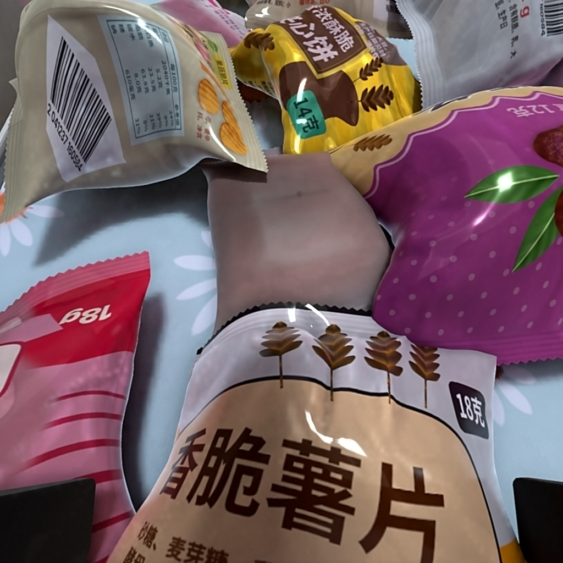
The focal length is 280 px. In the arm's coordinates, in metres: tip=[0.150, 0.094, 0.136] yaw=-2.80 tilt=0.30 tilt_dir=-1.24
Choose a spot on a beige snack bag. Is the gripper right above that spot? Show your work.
Beige snack bag: at (73, 100)
Spot straight below the gripper: (295, 476)
Gap right in the image ≈ -0.079 m
Gap up in the image ≈ 0.119 m
Image right, in the arm's axes = (cos(yaw), sin(yaw)) = (cos(-2.80), sin(-2.80)) = (-0.942, -0.335)
Image up, in the arm's axes = (-sin(yaw), cos(yaw)) = (0.335, -0.942)
Move = gap right · image right + gap up · image up = -0.079 · (-0.942, -0.335) + 0.119 · (0.335, -0.942) = (0.114, -0.086) m
New position = tip + move = (0.150, 0.094) + (0.114, -0.086) = (0.264, 0.008) m
Distance to move = √(0.114² + (-0.086)²) = 0.143 m
Lined up (within 0.02 m)? 0.143 ≥ 0.02, so no
